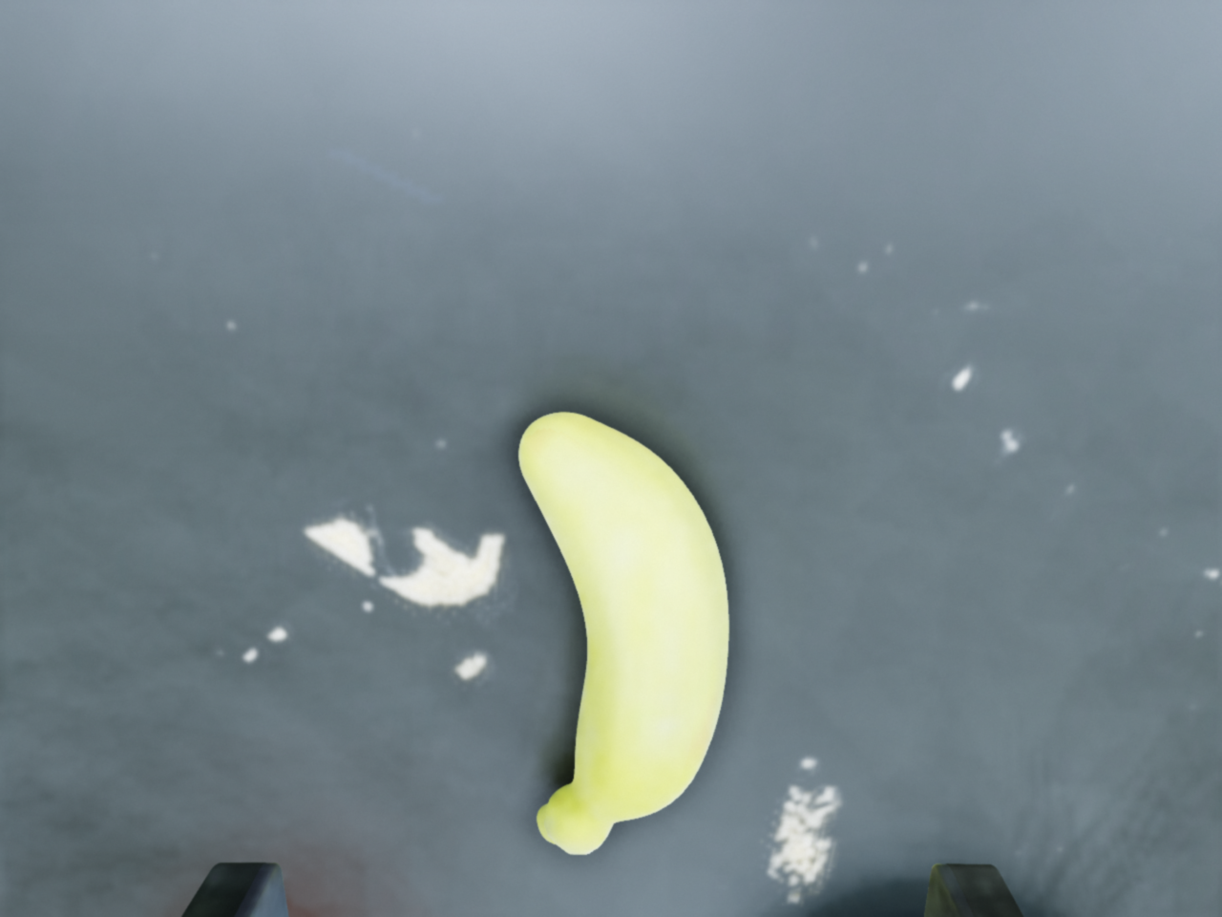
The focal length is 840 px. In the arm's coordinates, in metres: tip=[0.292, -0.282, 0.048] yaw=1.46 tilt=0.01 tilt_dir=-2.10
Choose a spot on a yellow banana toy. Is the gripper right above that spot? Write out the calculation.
Yellow banana toy: pixel (596, 487)
Spot straight below the gripper: (611, 665)
Error right in the picture ≈ -0.003 m
Error up in the picture ≈ 0.033 m
Picture right, in the arm's axes = (cos(yaw), sin(yaw)) = (cos(1.46), sin(1.46)) = (0.111, 0.994)
Picture up, in the arm's axes = (-sin(yaw), cos(yaw)) = (-0.994, 0.111)
Move = error right × picture right + error up × picture up = -0.003 × (0.111, 0.994) + 0.033 × (-0.994, 0.111) = (-0.033, 0.001) m
New position = tip + move = (0.292, -0.282) + (-0.033, 0.001) = (0.259, -0.281) m
Distance to move = √((-0.033)² + 0.001²) = 0.033 m
Lined up (within 0.02 m)? 0.033 ≥ 0.02, so no
